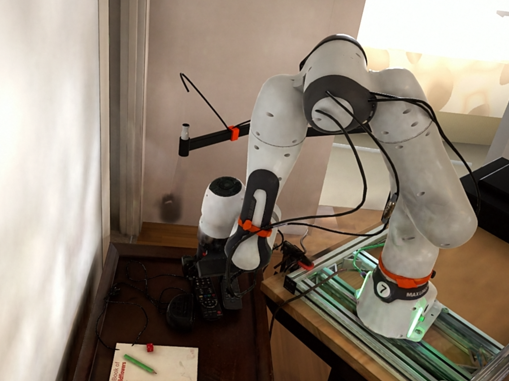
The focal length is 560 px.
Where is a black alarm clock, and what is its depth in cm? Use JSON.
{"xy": [179, 310], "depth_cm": 134.9}
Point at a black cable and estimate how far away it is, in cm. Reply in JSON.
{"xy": [115, 290], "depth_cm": 141.2}
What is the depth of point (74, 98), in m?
1.115
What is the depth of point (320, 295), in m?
1.367
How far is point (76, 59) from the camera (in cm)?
110.0
